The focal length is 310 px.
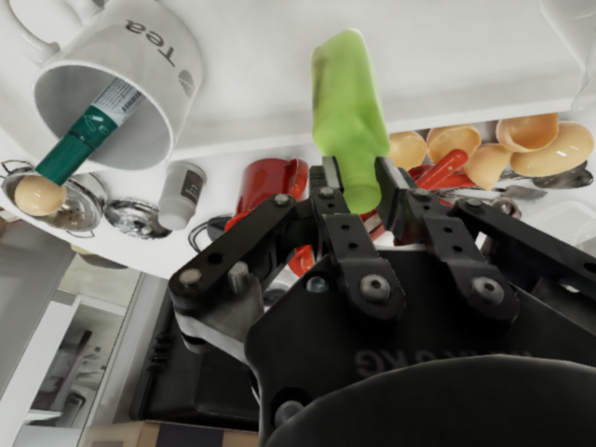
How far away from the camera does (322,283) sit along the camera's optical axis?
0.279 feet

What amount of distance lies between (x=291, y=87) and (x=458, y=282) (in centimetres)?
24.2

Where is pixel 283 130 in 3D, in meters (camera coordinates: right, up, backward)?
(-0.014, 0.084, -0.284)

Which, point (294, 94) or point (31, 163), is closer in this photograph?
point (294, 94)

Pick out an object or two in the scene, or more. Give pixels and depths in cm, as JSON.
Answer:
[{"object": "small cylindrical container", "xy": [188, 181], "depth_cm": 33.5}, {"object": "lime green bottle", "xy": [347, 139], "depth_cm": 15.3}]

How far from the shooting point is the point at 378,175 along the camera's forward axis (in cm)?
15.3

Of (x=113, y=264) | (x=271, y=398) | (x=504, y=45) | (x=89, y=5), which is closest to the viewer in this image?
(x=271, y=398)

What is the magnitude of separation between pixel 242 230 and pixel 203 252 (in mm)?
15

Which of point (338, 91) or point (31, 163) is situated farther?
point (31, 163)

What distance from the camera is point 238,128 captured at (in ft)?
0.953

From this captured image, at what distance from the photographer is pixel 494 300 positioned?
69mm

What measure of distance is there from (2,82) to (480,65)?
408mm

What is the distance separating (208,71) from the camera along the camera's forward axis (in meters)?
0.261

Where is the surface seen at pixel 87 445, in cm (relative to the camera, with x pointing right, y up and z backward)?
(-51.4, -54.0, -74.5)

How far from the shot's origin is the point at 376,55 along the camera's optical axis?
250 mm

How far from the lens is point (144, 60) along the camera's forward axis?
0.602 ft

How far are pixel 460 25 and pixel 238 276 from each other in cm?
25.7

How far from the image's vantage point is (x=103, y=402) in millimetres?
878
